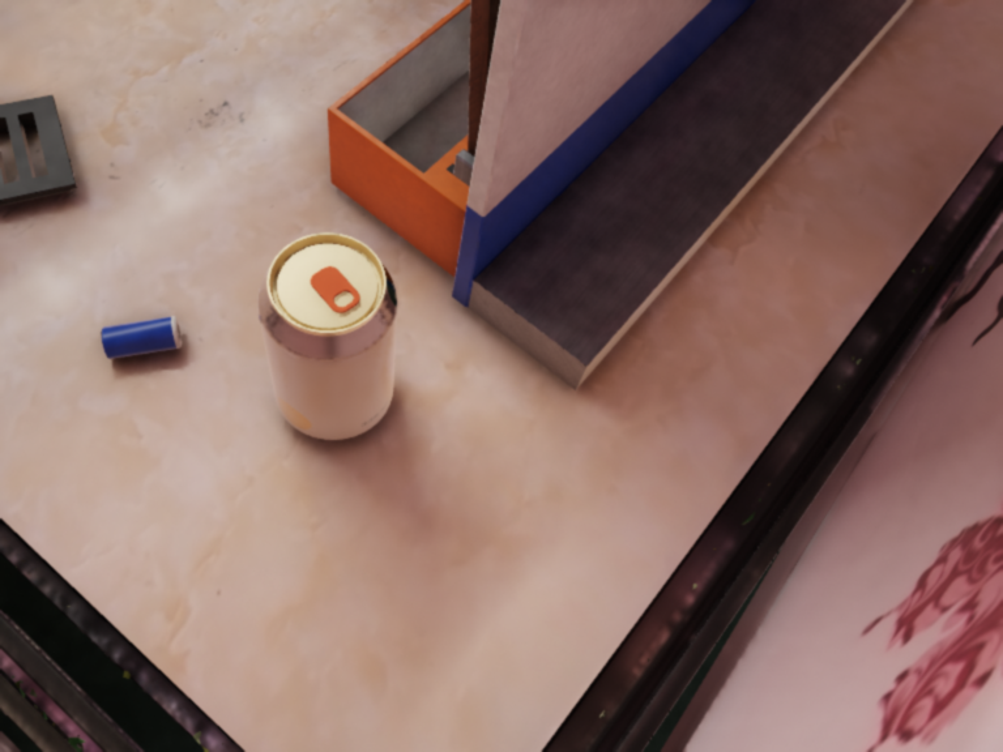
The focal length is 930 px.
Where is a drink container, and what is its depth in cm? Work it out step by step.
Position in the image: (346, 380)
Edge pixels: (262, 336), (395, 336)
Span in the image = 395 − 262 = 133 px
Physical span ≈ 6.2 cm
Distance = focal length × physical span ÷ span in the image = 930 × 6.2 ÷ 133 = 43.4 cm
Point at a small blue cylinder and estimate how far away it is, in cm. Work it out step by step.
Position in the image: (145, 344)
Edge pixels: (102, 343), (180, 331)
Span in the image = √((180 − 102)² + (343 − 331)²) = 79 px
Physical span ≈ 4.2 cm
Distance = focal length × physical span ÷ span in the image = 930 × 4.2 ÷ 79 = 49.4 cm
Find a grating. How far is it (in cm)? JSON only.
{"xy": [60, 170], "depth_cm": 56.0}
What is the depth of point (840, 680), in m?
0.39
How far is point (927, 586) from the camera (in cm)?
38.3
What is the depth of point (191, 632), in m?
0.47
